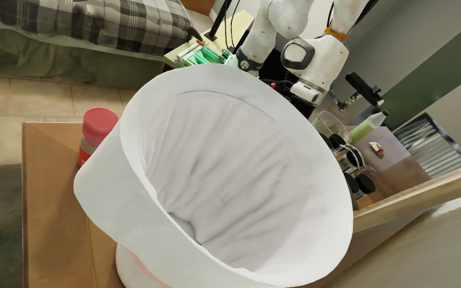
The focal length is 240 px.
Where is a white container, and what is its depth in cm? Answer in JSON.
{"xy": [235, 169], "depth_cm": 38.6}
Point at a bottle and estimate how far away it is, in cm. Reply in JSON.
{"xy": [368, 127], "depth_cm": 104.4}
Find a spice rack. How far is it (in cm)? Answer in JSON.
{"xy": [353, 153], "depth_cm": 49.3}
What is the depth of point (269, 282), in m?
0.160
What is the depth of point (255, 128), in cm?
34.4
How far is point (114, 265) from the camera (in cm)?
40.3
